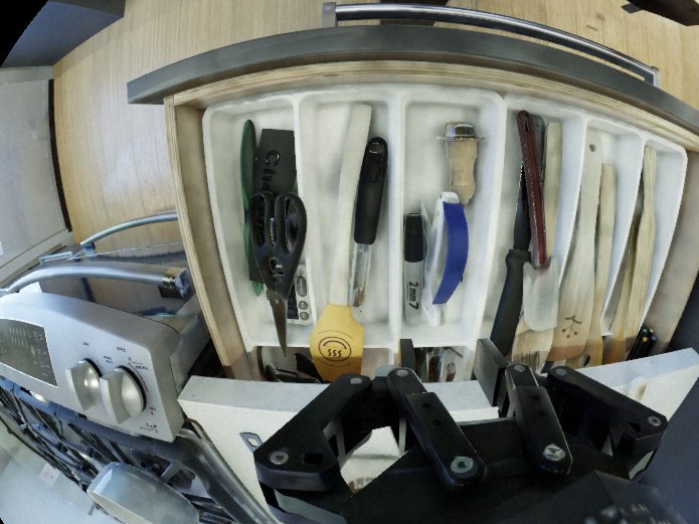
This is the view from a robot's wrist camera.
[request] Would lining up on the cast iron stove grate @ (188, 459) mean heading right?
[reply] No
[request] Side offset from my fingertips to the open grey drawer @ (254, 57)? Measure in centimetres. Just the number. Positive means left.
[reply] 12.1
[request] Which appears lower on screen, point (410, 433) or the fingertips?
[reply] Point (410, 433)
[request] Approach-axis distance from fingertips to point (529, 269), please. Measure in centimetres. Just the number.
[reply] 14.9
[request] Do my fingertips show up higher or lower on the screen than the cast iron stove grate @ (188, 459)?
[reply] Higher
